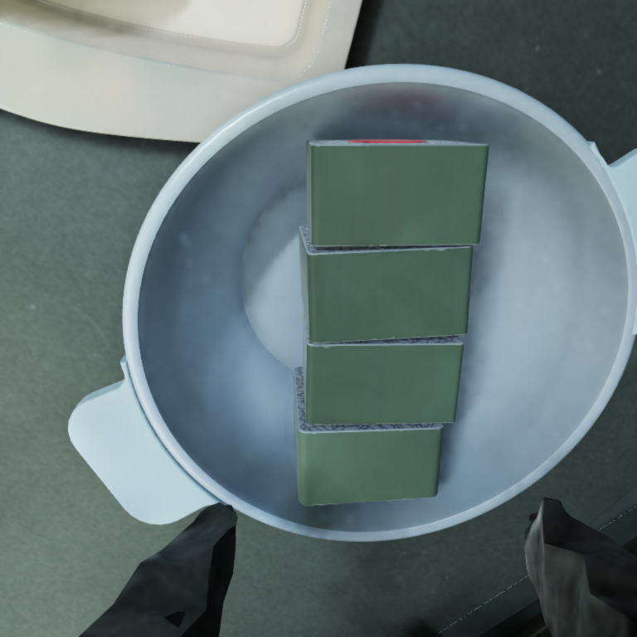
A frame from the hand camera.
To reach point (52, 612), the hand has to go left.
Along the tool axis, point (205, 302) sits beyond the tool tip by 7.2 centimetres.
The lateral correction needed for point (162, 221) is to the left.
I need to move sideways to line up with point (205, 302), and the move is 4.5 centimetres to the left.
